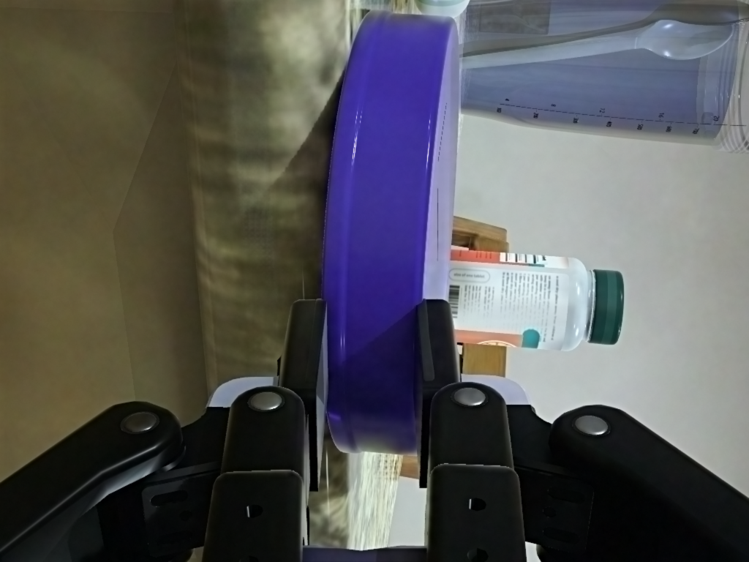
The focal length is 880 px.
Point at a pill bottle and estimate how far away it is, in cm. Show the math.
Location: (511, 281)
Endpoints: (517, 347), (524, 253)
Span in the image = sqrt((524 - 517)^2 + (347 - 253)^2) = 94 px
Actual span: about 5.0 cm
Depth = focal length * actual span / span in the image = 880 * 5.0 / 94 = 46.8 cm
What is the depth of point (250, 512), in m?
0.113
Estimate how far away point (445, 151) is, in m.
0.217
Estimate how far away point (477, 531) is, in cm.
10.8
